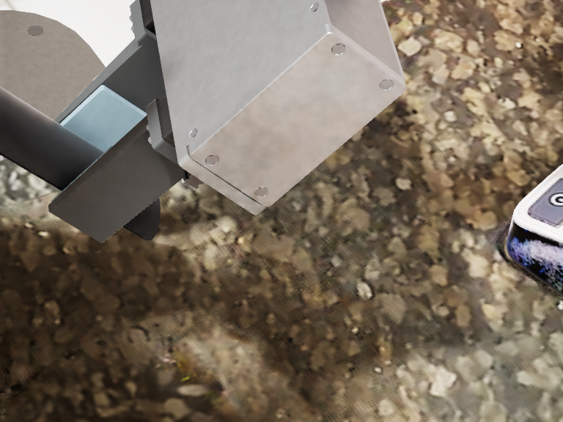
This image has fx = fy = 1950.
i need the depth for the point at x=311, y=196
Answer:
952 millimetres
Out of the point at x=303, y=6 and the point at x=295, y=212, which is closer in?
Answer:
the point at x=303, y=6
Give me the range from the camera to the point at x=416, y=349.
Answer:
893 millimetres
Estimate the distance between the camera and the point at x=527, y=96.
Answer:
1012 millimetres
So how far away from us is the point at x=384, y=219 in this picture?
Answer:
946 millimetres
